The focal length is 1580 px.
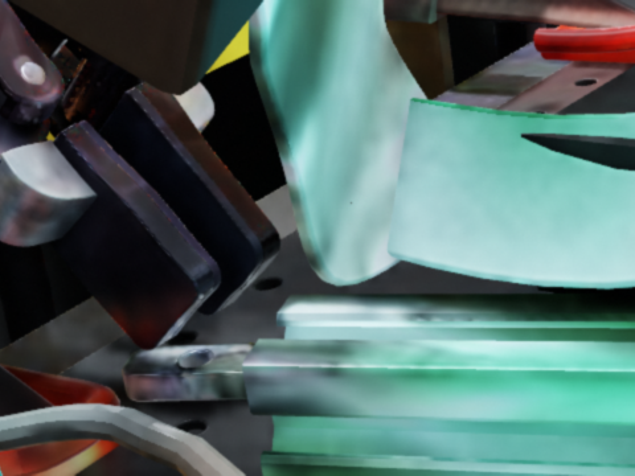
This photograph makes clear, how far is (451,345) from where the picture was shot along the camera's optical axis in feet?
0.73

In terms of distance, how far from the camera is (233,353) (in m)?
0.27

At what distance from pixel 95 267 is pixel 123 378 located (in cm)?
2.1

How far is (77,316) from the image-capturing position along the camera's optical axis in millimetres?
347

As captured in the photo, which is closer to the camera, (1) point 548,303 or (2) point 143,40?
(2) point 143,40

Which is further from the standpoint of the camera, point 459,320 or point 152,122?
point 152,122

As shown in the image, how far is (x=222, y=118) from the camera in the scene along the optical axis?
113.7 cm

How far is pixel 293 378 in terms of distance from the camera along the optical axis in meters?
0.22

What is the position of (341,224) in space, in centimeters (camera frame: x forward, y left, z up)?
(22.5, -0.3, 0.2)

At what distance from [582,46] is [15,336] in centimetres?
86.2

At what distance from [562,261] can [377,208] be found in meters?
0.03

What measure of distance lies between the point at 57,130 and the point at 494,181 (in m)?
0.09

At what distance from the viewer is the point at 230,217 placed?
0.26 m

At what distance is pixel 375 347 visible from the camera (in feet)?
0.74

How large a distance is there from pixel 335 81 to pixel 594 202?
0.133 ft

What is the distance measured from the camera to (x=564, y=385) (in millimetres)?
211

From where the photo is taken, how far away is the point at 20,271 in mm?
1188

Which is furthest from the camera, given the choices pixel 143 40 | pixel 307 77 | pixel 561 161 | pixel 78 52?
pixel 78 52

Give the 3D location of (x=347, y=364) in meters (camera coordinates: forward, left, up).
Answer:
(0.221, -0.004, -0.018)

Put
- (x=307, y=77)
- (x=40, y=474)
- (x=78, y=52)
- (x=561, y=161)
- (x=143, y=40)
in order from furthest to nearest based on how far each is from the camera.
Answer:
(x=78, y=52) > (x=40, y=474) > (x=561, y=161) > (x=307, y=77) > (x=143, y=40)

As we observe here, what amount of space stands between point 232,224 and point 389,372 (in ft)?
0.18

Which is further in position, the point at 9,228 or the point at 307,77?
the point at 9,228

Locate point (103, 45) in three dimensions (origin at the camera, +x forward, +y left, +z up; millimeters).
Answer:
(114, 15, 14)
